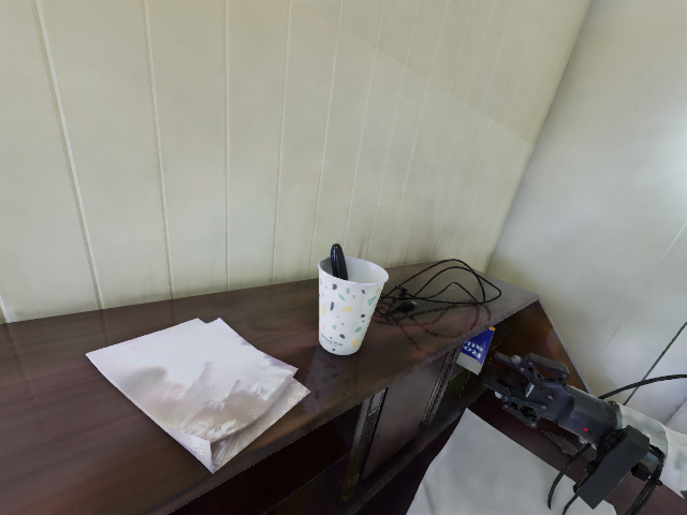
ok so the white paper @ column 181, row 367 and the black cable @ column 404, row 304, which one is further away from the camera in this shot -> The black cable.
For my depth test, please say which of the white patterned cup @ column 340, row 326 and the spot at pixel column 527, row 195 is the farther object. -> The spot at pixel column 527, row 195.
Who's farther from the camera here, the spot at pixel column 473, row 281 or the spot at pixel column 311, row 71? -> The spot at pixel column 473, row 281.
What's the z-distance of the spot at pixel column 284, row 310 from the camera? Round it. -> 38 cm.
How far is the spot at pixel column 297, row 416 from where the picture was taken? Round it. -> 22 cm.
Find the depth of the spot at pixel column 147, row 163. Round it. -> 31 cm.
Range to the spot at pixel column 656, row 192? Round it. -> 74 cm.
